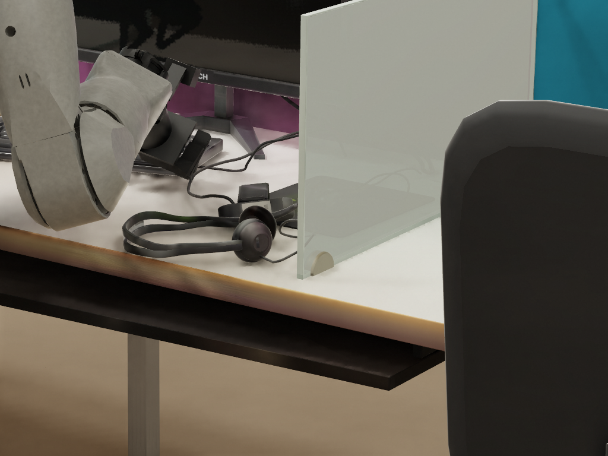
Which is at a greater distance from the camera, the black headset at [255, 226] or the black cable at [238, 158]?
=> the black cable
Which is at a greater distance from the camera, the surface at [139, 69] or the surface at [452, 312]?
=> the surface at [139, 69]
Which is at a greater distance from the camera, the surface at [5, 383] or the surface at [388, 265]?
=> the surface at [5, 383]
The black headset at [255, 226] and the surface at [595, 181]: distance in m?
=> around 0.66 m
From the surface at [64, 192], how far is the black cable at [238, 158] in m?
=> around 0.74 m
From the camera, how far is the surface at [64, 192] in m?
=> around 2.27 m
